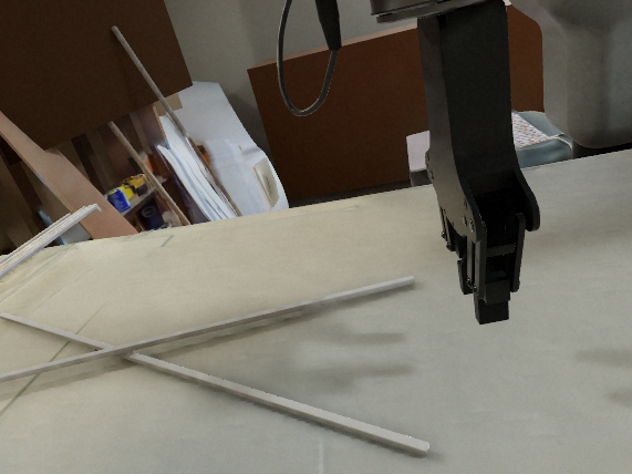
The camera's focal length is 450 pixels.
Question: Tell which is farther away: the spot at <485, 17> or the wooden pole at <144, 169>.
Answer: the wooden pole at <144, 169>

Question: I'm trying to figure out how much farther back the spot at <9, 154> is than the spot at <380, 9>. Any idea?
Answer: 104 cm

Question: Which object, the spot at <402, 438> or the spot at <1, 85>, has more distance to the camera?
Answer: the spot at <1, 85>

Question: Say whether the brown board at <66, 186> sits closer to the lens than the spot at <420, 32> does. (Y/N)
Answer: N

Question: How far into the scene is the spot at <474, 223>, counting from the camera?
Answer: 18 cm

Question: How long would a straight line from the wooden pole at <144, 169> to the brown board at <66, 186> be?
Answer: 46 cm

